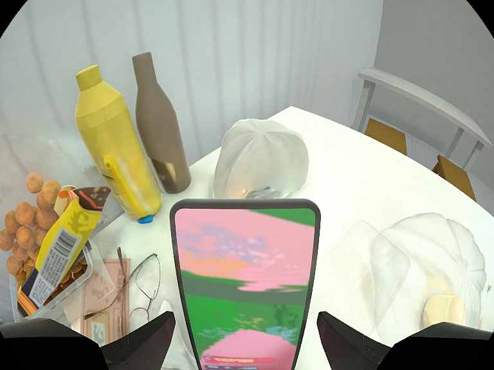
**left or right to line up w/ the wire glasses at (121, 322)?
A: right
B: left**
B

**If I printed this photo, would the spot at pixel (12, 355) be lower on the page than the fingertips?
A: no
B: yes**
B

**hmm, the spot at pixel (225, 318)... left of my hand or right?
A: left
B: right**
A

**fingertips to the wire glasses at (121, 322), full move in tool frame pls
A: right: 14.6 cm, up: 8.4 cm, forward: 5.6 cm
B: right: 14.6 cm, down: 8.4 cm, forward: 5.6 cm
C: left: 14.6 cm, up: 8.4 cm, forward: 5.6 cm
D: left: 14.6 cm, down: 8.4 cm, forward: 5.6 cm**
D

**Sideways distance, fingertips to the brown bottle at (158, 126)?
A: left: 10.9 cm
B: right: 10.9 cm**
A

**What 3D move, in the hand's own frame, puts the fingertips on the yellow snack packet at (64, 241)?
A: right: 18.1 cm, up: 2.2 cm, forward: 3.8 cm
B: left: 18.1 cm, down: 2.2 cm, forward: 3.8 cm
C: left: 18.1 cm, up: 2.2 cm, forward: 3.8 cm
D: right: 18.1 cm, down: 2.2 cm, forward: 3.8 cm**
C

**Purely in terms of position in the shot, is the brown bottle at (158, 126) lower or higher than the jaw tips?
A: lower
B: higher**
B

